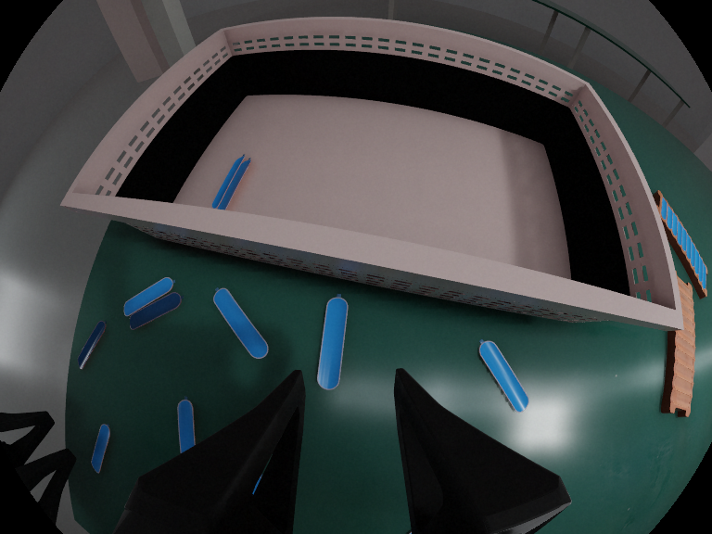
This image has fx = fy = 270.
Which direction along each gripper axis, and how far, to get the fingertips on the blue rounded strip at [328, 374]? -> 1.4 cm left, then 4.3 cm down, then 4.9 cm forward.
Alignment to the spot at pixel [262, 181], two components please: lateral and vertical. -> 7.6 cm left, then 6.9 cm up.
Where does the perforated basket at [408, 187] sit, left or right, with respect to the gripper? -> Right.
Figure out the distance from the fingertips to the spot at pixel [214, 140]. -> 27.7 cm.
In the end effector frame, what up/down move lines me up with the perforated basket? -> 6.2 cm up.
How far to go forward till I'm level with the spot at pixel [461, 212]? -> 12.7 cm.
